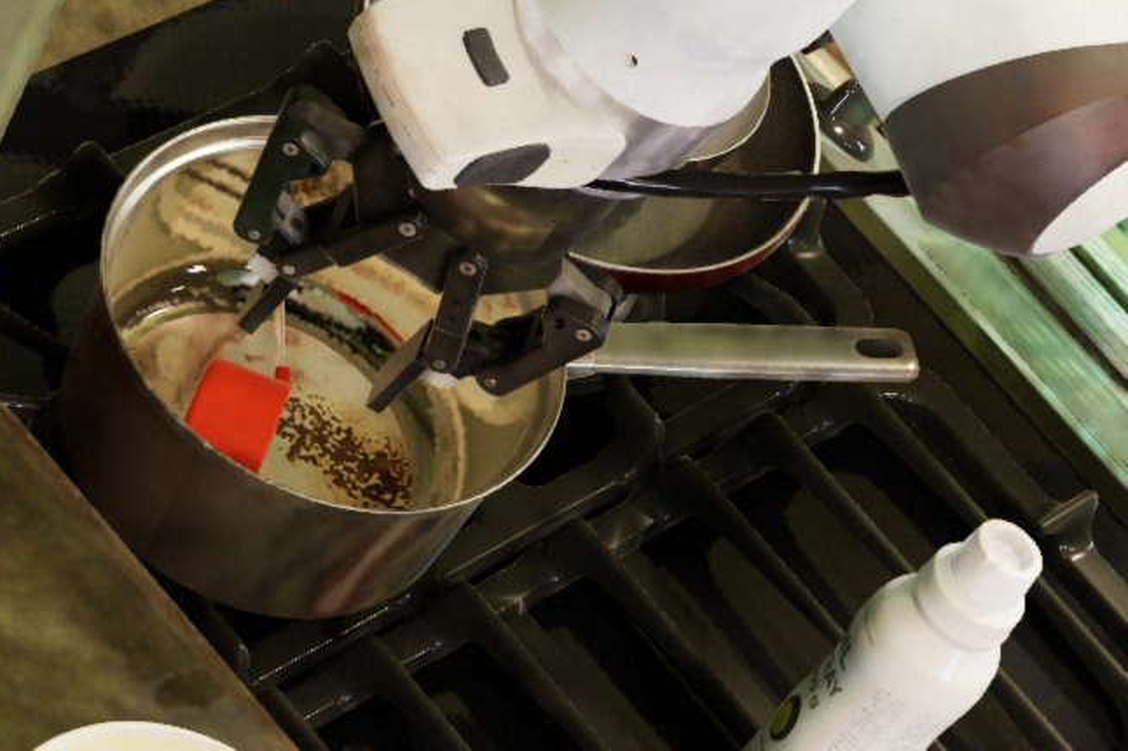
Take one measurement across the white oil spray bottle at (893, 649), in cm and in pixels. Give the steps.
Real size ≈ 5.2 cm
Edge pixels: (854, 616), (967, 710)
Size in pixels = √((967 - 854)² + (710 - 616)²) = 147 px
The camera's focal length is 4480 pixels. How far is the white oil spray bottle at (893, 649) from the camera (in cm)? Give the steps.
Depth = focal length · real size / size in pixels = 4480 · 5.2 / 147 = 158.5 cm
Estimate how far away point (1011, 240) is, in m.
1.44
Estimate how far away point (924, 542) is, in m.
1.87
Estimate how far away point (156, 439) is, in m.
1.59
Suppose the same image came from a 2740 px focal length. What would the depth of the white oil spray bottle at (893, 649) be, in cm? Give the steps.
Depth = focal length · real size / size in pixels = 2740 · 5.2 / 147 = 96.9 cm
